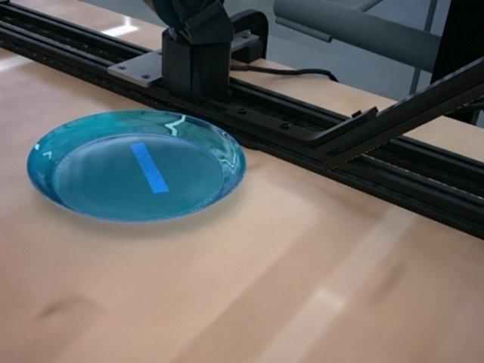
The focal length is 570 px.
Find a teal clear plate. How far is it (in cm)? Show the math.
Pixel: (70, 167)
Edges: (26, 166), (246, 166)
Size in pixels = 246 - 26 = 220 px
Physical size ≈ 15.8 cm
Depth = focal length · physical size / size in pixels = 570 · 15.8 / 220 = 40.9 cm
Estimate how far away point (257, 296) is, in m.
0.330
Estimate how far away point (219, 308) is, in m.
0.320
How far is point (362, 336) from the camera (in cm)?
31.1
